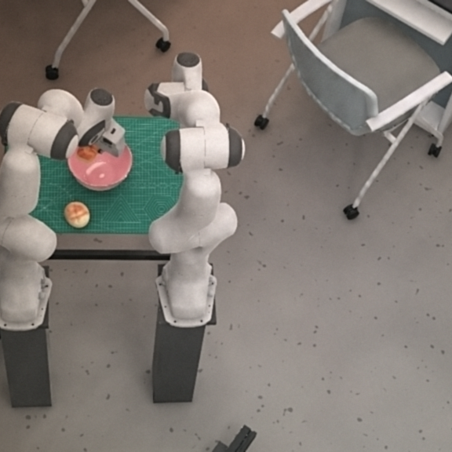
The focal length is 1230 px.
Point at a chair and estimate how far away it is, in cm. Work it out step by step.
Pixel: (370, 78)
Edges: (277, 24), (397, 145)
Size in the image = sqrt((397 - 277)**2 + (145 - 24)**2) = 170 px
Physical size ~ 64.8 cm
Depth = focal length * physical size / size in the image = 1230 * 64.8 / 170 = 468.8 cm
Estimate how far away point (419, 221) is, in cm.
496.8
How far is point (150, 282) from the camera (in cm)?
468.1
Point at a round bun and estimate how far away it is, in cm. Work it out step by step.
Pixel: (76, 212)
Edges: (64, 215), (89, 215)
Size in the image = 89 - 64 = 25 px
Physical size ~ 7.8 cm
Depth = focal length * physical size / size in the image = 1230 * 7.8 / 25 = 383.8 cm
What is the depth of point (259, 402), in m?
4.490
